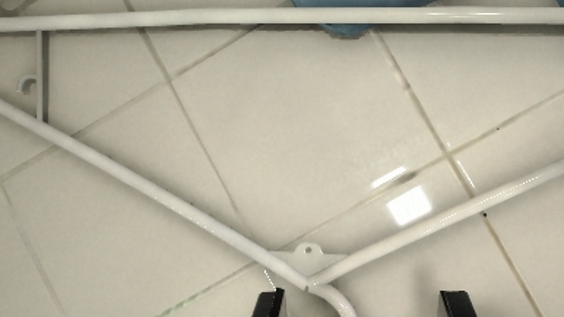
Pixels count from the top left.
For this image, is the spot at pixel (126, 2) less than 6.7in away from the camera? Reply YES or NO. NO.
what is distance of the white clothing hanger near (297, 270) to the camera
Use inches. 11
Quick one: the spot at pixel (411, 287) or the spot at pixel (3, 187), which is farther out from the camera? spot at pixel (3, 187)
What's the depth to the spot at pixel (517, 241) in inches? 11
The white clothing hanger near (297, 270) is how far from the spot at pixel (126, 2) in inches? 7
